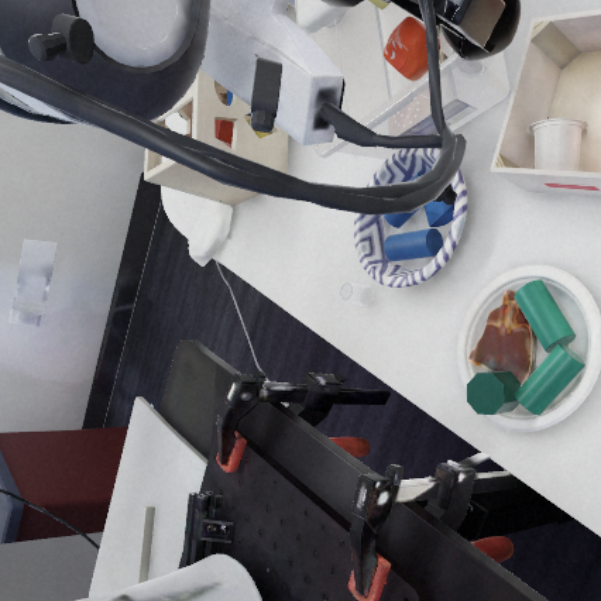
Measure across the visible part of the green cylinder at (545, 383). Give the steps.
Real size ≈ 6.3 cm
Edge pixels: (525, 407), (573, 352)
Size in the image = √((573 - 525)² + (407 - 352)²) = 73 px
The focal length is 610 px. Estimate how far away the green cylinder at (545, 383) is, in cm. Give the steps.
Depth = focal length × real size / size in the image = 610 × 6.3 / 73 = 52.6 cm
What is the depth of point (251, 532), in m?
0.59
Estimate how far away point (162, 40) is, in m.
0.23
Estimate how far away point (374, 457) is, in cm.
173.1
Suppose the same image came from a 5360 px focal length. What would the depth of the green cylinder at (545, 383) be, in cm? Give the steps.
Depth = focal length × real size / size in the image = 5360 × 6.3 / 73 = 462.6 cm
